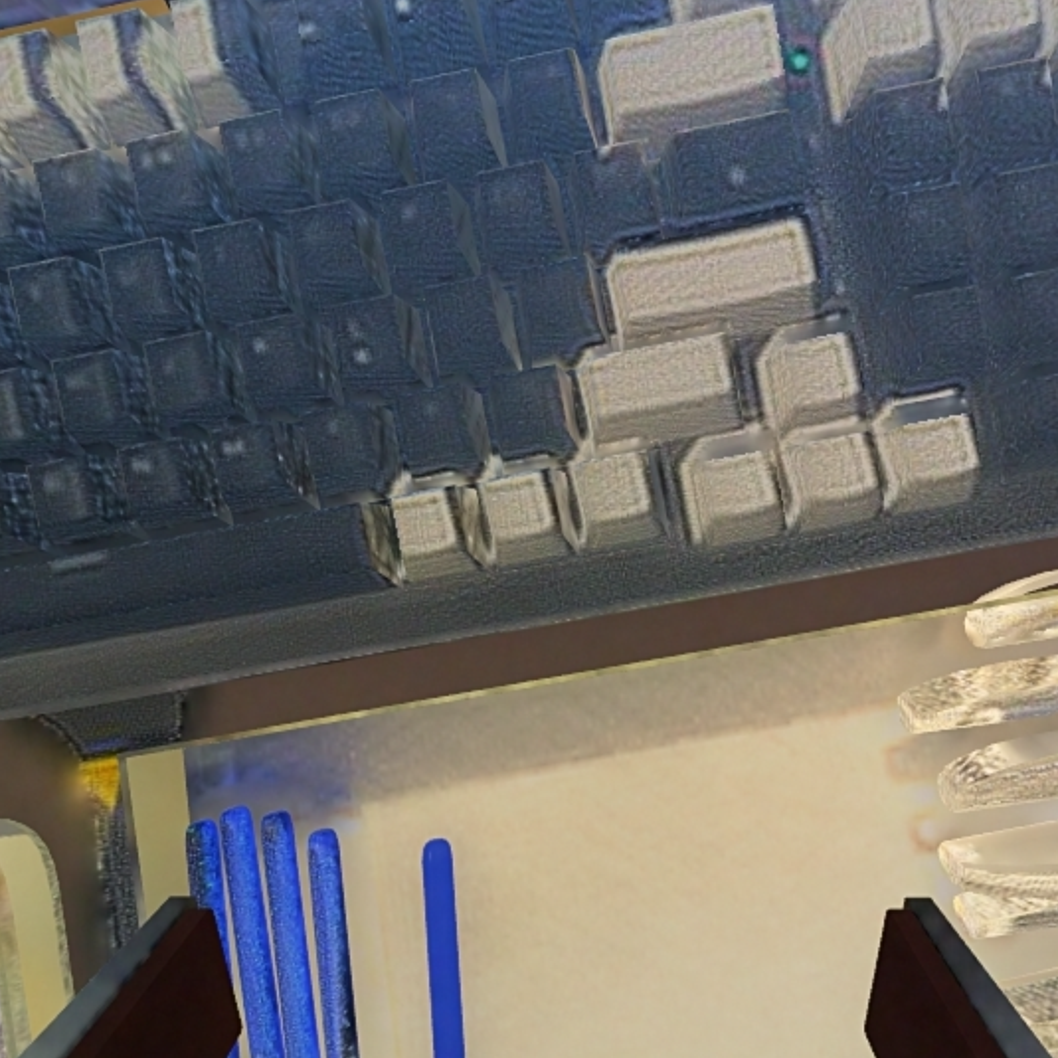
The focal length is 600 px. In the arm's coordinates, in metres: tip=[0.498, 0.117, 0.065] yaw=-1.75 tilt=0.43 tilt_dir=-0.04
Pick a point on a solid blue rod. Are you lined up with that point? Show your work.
Solid blue rod: pixel (447, 1013)
Spot straight below the gripper: (580, 864)
Offset right in the image ~ -0.026 m
Offset up in the image ~ -0.028 m
Image right, in the arm's axes = (cos(yaw), sin(yaw)) = (cos(-1.75), sin(-1.75)) = (-0.178, -0.984)
Image up, in the arm's axes = (-sin(yaw), cos(yaw)) = (0.984, -0.178)
Move = offset right * image right + offset up * image up = -0.026 * (-0.178, -0.984) + (-0.028) * (0.984, -0.178) = (-0.023, 0.031) m
New position = tip + move = (0.498, 0.117) + (-0.023, 0.031) = (0.475, 0.148) m
Distance to move = sqrt((-0.023)**2 + 0.031**2) = 0.039 m
Lined up (within 0.02 m)? 0.039 >= 0.02, so no
